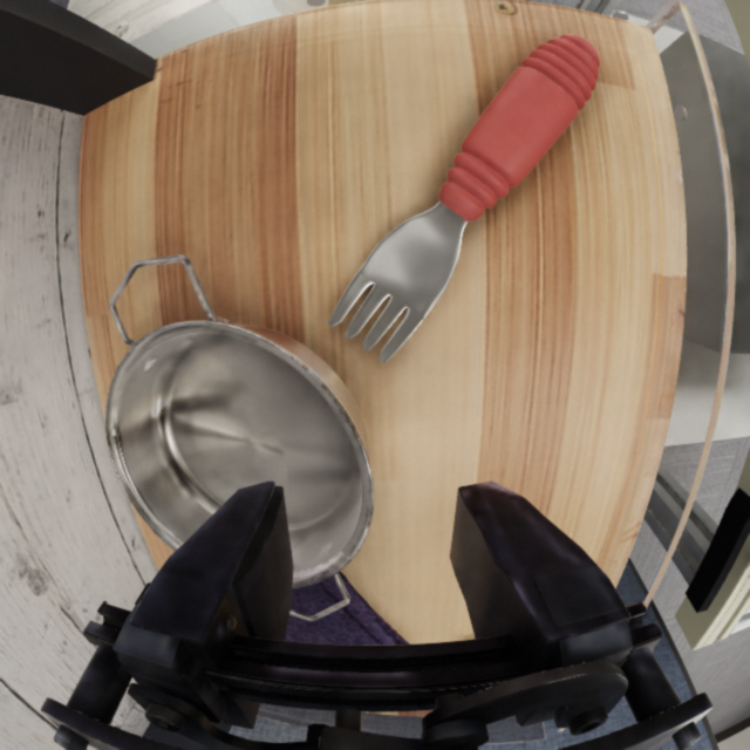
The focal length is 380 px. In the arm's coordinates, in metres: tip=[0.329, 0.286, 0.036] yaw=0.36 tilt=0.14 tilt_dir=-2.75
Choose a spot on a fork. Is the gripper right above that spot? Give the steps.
Fork: pixel (565, 61)
Spot straight below the gripper: (392, 433)
Offset right in the picture ≈ 0.055 m
Offset up in the picture ≈ 0.129 m
Picture right, in the arm's axes = (cos(yaw), sin(yaw)) = (cos(0.36), sin(0.36)) = (0.936, 0.352)
Picture up, in the arm's axes = (-sin(yaw), cos(yaw)) = (-0.352, 0.936)
Move = offset right × picture right + offset up × picture up = 0.055 × (0.936, 0.352) + 0.129 × (-0.352, 0.936) = (0.006, 0.140) m
Target = tip + move = (0.329, 0.286) + (0.006, 0.140) = (0.335, 0.426) m
Distance to move = √(0.006² + 0.140²) = 0.140 m
Lined up (within 0.02 m)? 0.140 ≥ 0.02, so no
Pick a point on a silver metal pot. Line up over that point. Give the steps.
Silver metal pot: pixel (169, 459)
Spot straight below the gripper: (392, 433)
Offset right in the picture ≈ -0.097 m
Offset up in the picture ≈ -0.020 m
Picture right, in the arm's axes = (cos(yaw), sin(yaw)) = (cos(0.36), sin(0.36)) = (0.936, 0.352)
Picture up, in the arm's axes = (-sin(yaw), cos(yaw)) = (-0.352, 0.936)
Move = offset right × picture right + offset up × picture up = -0.097 × (0.936, 0.352) + (-0.020) × (-0.352, 0.936) = (-0.084, -0.053) m
Target = tip + move = (0.329, 0.286) + (-0.084, -0.053) = (0.245, 0.233) m
Distance to move = √((-0.084)² + (-0.053)²) = 0.099 m
Already lined up (within 0.02 m)? 0.099 ≥ 0.02, so no
